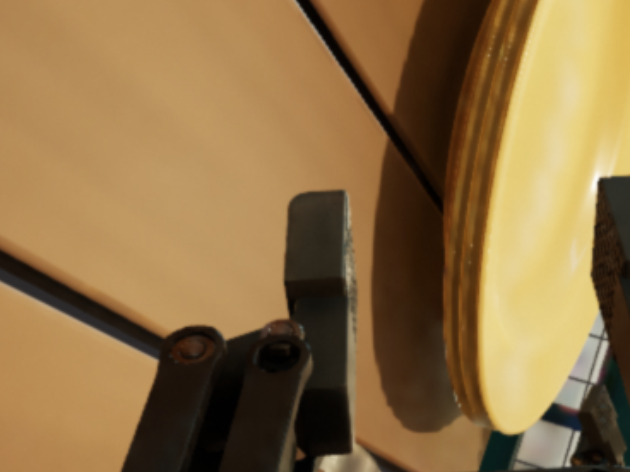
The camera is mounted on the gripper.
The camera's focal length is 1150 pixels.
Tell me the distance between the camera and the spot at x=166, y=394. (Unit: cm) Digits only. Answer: 13.1
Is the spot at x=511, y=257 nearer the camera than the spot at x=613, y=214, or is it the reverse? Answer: spot at x=613, y=214
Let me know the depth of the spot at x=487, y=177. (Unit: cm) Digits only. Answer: 34.0
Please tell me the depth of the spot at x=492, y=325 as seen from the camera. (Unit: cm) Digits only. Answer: 36.3
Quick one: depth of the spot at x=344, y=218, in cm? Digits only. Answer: 15.2
